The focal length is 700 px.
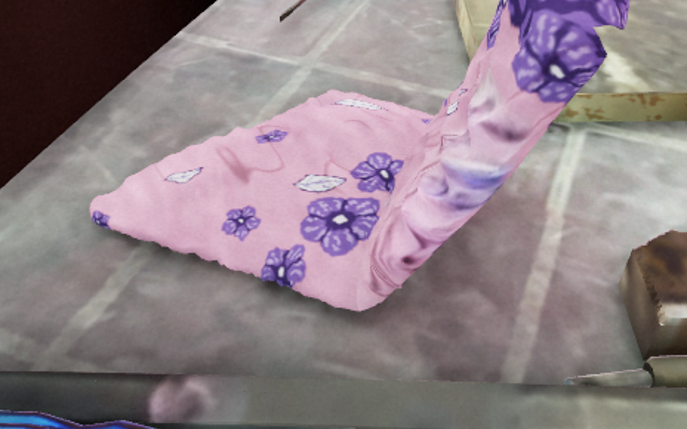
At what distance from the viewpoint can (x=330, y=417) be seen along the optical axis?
0.650ft

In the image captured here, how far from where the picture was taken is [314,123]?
30.3 centimetres

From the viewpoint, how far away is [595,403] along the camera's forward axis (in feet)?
0.650

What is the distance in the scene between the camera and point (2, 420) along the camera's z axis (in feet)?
0.617

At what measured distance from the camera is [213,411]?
7.89 inches

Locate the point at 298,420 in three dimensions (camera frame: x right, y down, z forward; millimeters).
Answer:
(-13, 59, 198)

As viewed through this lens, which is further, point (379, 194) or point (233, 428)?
point (379, 194)

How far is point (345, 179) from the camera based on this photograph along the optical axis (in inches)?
10.52

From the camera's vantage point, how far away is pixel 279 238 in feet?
0.824

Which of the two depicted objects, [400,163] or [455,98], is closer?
[455,98]

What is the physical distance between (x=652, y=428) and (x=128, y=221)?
0.192 m

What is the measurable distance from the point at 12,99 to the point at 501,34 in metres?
0.620

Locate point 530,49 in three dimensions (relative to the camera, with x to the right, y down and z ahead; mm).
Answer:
(40, -35, 149)

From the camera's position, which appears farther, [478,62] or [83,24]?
[83,24]

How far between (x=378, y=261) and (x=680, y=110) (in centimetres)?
19.3

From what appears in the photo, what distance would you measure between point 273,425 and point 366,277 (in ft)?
0.182

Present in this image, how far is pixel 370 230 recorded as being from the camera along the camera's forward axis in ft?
0.821

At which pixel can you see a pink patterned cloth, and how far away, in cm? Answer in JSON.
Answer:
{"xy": [347, 166], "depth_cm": 27.8}
